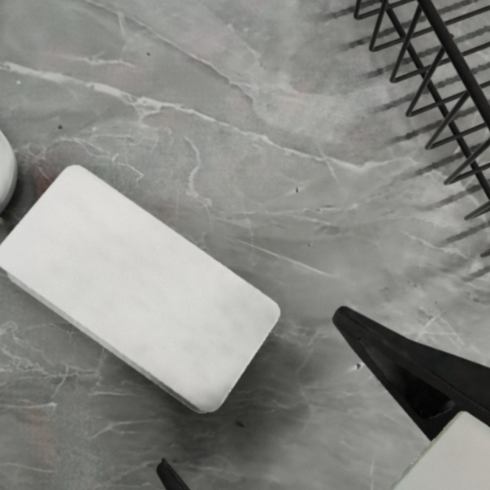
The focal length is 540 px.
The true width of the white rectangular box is 7.8 centimetres.
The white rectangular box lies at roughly 27.3 centimetres from the camera.
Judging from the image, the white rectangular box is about 13.8 centimetres long.
